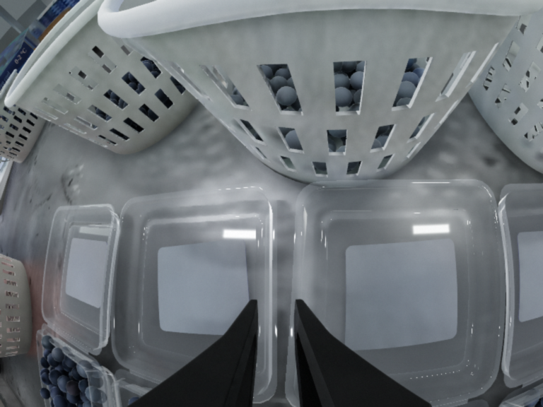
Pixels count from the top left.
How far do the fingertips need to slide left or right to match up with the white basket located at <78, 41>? 4.1 inches left
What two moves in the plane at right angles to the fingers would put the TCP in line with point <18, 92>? 6.0 inches left; 4.5 inches up
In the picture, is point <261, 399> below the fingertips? yes
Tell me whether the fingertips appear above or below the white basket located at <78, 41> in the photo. below
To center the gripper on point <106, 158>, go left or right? left
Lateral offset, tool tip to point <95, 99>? 4.6 inches left
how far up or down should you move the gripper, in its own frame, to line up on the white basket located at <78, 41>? 5.3 inches up
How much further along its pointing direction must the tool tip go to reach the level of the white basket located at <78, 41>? 0.9 inches
